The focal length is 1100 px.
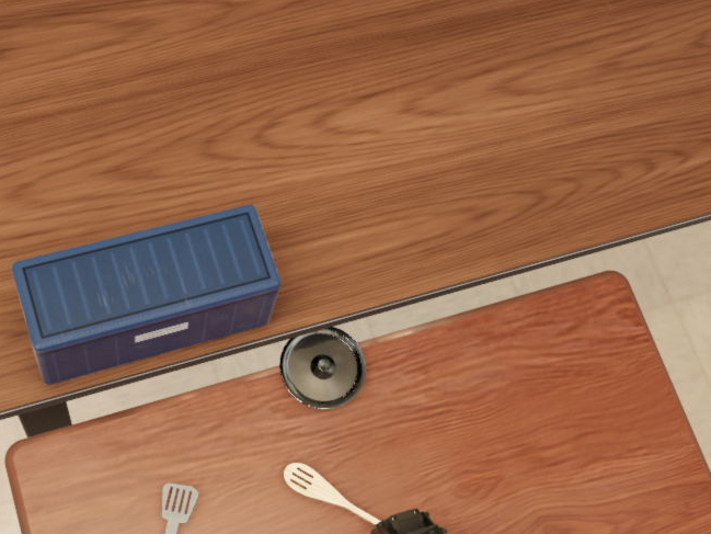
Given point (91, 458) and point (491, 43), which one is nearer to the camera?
point (91, 458)

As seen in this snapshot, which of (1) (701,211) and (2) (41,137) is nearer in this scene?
(2) (41,137)

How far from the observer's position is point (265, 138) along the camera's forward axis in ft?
4.024

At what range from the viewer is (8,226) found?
1.136 meters

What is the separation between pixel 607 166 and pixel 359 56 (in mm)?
316

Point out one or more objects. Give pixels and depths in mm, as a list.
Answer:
- wooden slotted spoon (327, 496): 1180 mm
- round pot lid (320, 358): 1240 mm
- gray slotted spatula (178, 518): 1146 mm
- blue bin (136, 307): 1004 mm

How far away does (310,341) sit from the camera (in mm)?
1247

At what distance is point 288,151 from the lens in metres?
1.225

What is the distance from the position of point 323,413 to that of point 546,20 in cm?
55.3

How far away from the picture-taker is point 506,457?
4.062 ft

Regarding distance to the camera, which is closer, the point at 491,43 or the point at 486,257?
the point at 486,257

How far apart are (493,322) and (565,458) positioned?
17.7 centimetres

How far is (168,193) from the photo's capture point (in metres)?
1.181

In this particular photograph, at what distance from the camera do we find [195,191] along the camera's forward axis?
3.896 feet

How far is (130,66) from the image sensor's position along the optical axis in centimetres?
123.0

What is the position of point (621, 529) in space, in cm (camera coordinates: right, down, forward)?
(29.8, 29.4, 123.1)

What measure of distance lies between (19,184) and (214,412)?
12.57 inches

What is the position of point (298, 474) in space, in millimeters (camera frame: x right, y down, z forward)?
(-62, 224, 1186)
